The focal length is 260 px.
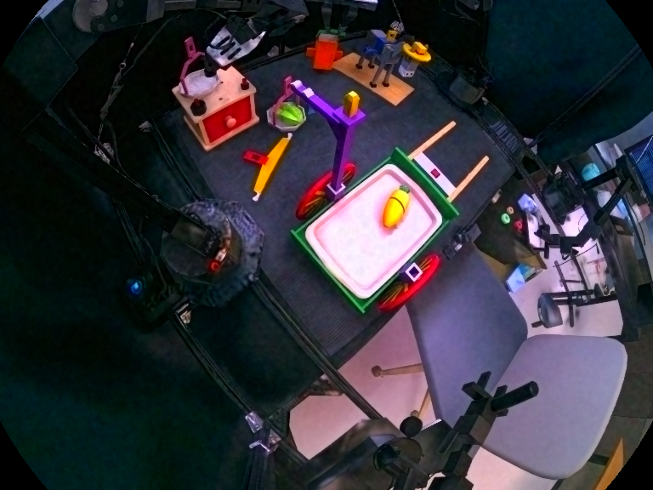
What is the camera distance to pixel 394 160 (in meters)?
0.455

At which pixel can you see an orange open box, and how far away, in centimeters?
(325, 54), 55.7 centimeters

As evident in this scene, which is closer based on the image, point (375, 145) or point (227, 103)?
point (227, 103)

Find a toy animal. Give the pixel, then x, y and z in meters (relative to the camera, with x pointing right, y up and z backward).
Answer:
(396,50), at (0.181, 0.502, -0.510)

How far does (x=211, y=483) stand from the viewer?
15.3 centimetres

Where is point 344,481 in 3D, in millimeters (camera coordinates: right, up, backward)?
(33, -424, -320)

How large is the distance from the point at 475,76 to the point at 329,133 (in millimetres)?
555

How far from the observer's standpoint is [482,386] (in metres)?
0.315

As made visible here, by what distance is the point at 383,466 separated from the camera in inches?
11.42

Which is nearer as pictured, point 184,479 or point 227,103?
point 184,479

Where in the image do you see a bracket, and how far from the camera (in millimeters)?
[339, 126], 252 millimeters

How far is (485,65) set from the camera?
54.4 centimetres

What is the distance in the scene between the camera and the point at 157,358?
0.294m

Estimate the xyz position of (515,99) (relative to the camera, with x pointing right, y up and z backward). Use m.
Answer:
(0.731, 0.563, -0.682)

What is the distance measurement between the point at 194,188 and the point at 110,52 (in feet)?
1.265

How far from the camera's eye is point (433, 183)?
433 millimetres

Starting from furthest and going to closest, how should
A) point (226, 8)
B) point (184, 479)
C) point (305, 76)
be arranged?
point (305, 76) > point (226, 8) > point (184, 479)

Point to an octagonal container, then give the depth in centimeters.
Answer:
(190, 90), 43.2 centimeters

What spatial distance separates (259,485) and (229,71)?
2.458ft

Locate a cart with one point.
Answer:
(437, 190)

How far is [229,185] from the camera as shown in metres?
0.508

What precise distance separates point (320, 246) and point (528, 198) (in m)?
1.009
